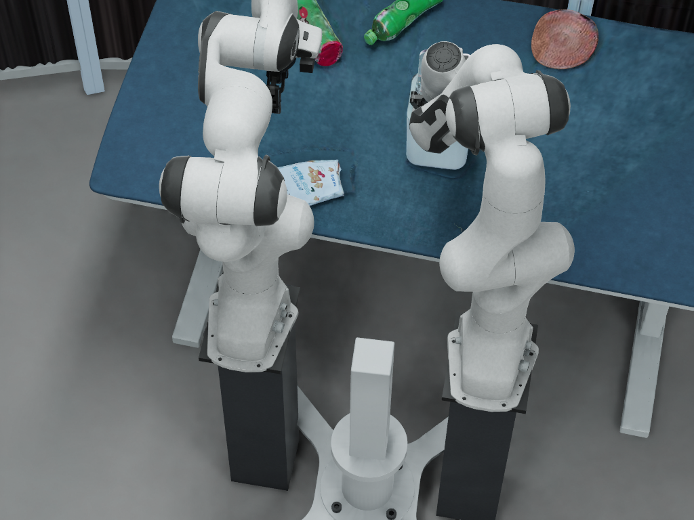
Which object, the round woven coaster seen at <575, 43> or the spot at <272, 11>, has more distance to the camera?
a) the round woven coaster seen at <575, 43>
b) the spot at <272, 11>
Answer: a
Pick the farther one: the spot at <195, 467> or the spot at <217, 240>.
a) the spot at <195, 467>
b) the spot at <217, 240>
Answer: a
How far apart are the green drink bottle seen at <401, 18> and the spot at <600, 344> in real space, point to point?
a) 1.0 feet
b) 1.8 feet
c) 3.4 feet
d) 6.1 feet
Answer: c
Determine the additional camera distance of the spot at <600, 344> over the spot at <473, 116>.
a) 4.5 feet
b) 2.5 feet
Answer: a
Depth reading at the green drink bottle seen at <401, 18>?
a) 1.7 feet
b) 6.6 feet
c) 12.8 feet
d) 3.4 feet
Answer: c
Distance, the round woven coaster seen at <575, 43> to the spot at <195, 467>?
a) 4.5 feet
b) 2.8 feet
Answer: a
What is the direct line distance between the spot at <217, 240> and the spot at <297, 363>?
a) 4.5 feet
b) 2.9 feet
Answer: a
